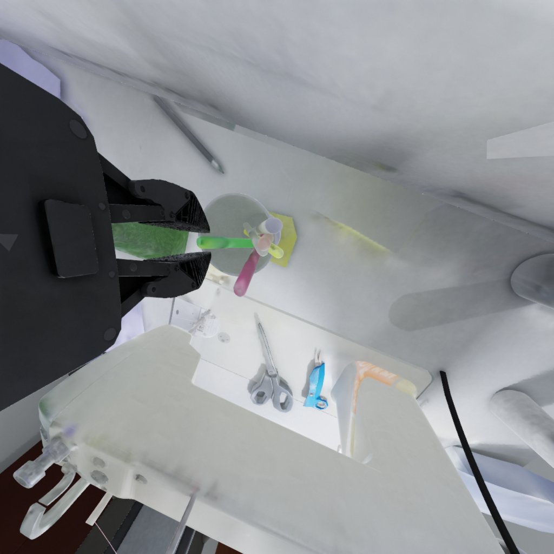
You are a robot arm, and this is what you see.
<question>Depth estimate for the spot at (454, 531), please. Use mm. Answer in JSON.</question>
<answer>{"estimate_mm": 168}</answer>
<question>What's the z-distance of the grey scissors at (268, 381) from the camera? Use mm. Answer in JSON.</question>
<answer>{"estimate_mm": 360}</answer>
<question>If you measured straight from the blue thread snips at (319, 377) to the green marker at (221, 243) with a ruler, what would you get? Use mm. Answer in JSON.</question>
<answer>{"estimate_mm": 289}</answer>
